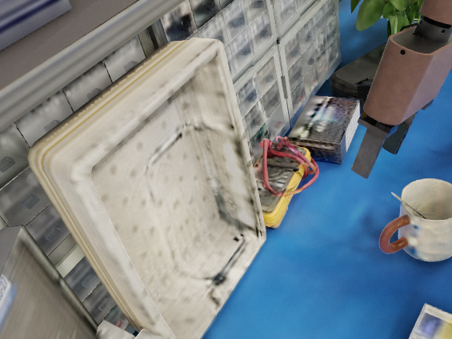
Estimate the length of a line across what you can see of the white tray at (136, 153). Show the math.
True size ≈ 25.1 cm
Edges: (84, 254), (248, 149)
Size in the image = sqrt((248 - 84)^2 + (254 - 149)^2) = 195 px
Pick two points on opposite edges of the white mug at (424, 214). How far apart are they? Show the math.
True size ≈ 11.7 cm
Edges: (416, 259), (431, 178)
Size in the image = sqrt((431 - 416)^2 + (259 - 178)^2) = 82 px
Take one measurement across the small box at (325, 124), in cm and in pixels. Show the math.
True size ≈ 11.0 cm
Edges: (300, 114), (353, 136)
Size in the image = sqrt((353 - 300)^2 + (136 - 114)^2) = 57 px
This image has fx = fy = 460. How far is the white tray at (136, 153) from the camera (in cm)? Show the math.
Distance = focal length * true size / size in the image = 460 * 25.1 / 195 = 59.2 cm
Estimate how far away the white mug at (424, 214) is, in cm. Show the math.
Distance = focal length * true size / size in the image = 460 * 11.7 / 82 = 65.6 cm
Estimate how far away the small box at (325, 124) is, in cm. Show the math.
Distance = focal length * true size / size in the image = 460 * 11.0 / 57 = 88.8 cm
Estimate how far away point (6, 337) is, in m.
0.403
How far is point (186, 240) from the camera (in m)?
0.699
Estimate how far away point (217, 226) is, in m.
0.758
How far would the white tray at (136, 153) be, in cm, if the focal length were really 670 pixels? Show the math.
Distance = focal length * true size / size in the image = 670 * 25.1 / 195 = 86.2 cm
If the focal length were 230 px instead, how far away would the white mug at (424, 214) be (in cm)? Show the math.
Distance = focal length * true size / size in the image = 230 * 11.7 / 82 = 32.8 cm
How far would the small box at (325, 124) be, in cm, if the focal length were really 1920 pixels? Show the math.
Distance = focal length * true size / size in the image = 1920 * 11.0 / 57 = 370.5 cm
